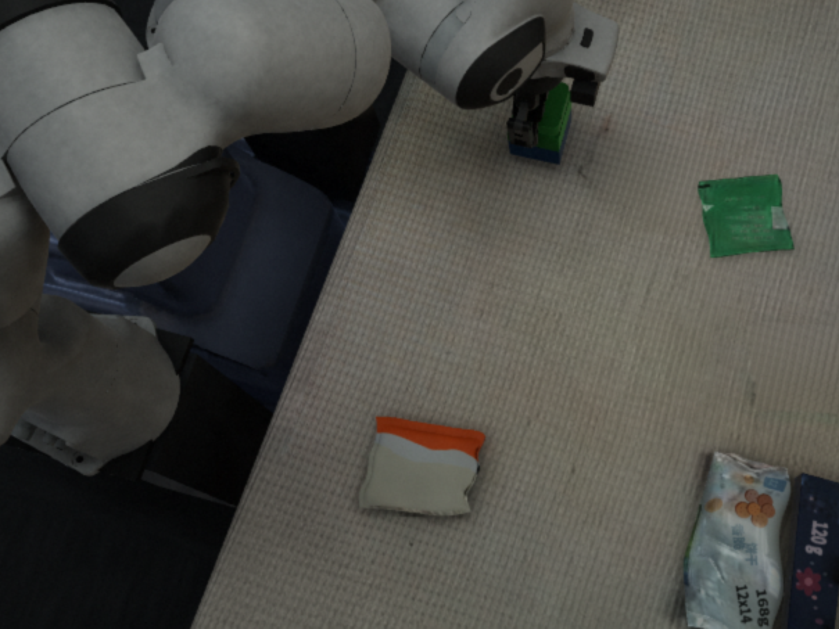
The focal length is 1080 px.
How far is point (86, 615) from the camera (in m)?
1.853
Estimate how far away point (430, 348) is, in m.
1.250
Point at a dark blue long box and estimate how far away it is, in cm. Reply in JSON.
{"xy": [810, 539], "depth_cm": 111.7}
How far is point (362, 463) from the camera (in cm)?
120.6
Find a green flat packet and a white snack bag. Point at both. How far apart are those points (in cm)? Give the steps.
Green flat packet: at (750, 215), depth ≈ 128.4 cm
White snack bag: at (731, 538), depth ≈ 112.7 cm
Offset across the image ≈ 34.3 cm
Depth offset = 128.4 - 112.7 = 15.7 cm
Straight-line distance = √(offset across the image² + depth offset²) = √(34.3² + 15.7²) = 37.7 cm
